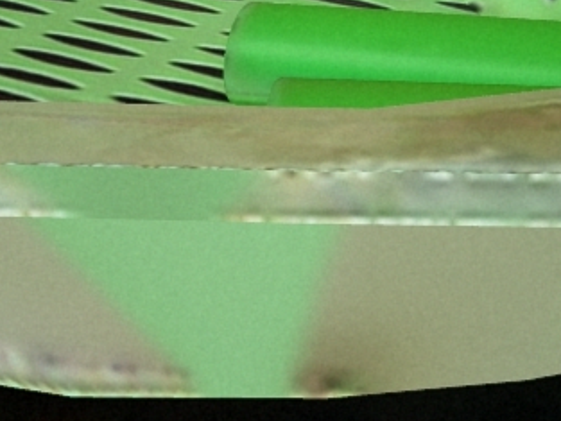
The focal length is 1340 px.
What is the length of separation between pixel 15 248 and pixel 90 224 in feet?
0.042

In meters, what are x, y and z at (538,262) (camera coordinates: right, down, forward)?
(0.038, 0.008, 0.195)

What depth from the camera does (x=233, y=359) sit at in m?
0.209

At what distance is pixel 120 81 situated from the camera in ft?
1.037

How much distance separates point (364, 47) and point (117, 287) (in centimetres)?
10.5

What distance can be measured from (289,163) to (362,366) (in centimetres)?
6.4

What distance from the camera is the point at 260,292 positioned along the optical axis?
0.195 m

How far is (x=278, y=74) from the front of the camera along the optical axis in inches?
11.19

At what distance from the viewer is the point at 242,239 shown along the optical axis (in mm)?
186

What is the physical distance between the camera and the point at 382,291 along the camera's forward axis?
19.4cm

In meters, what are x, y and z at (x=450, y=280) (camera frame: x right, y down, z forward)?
(0.025, 0.010, 0.195)

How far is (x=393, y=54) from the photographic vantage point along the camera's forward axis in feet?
0.915

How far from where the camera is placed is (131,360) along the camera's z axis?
0.211m

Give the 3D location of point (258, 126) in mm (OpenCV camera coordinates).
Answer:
(-3, -10, 165)

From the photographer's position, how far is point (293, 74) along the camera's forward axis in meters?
0.283
